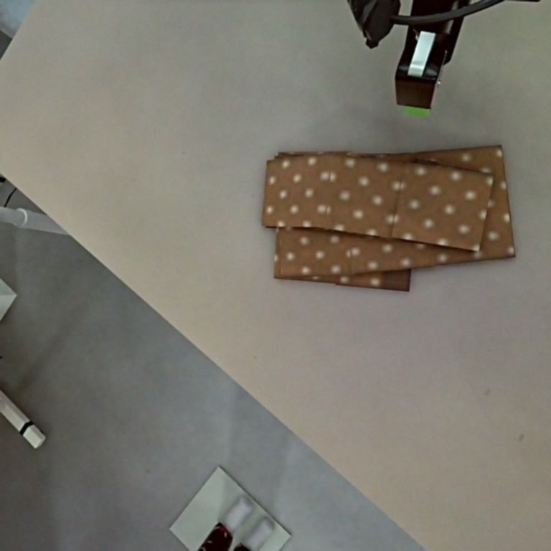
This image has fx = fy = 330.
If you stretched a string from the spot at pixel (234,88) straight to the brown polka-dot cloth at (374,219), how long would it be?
25.9 cm or so.

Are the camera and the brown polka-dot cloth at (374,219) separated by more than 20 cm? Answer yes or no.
yes

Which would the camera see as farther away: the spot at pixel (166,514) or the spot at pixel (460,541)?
That's the spot at pixel (166,514).

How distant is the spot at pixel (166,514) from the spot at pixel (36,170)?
Straight line: 148.3 cm.

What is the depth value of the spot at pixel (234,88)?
The spot at pixel (234,88) sits about 44.2 cm away.

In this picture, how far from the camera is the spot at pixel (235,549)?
It's about 124.2 cm away.

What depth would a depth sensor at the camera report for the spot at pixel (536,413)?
Somewhere near 35.9 cm.

